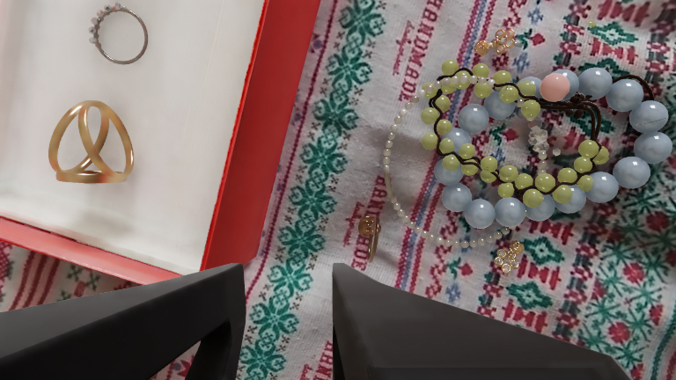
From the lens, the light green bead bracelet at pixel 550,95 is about sixteen centimetres away.
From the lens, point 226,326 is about nine centimetres away.
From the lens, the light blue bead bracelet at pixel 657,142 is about sixteen centimetres away.
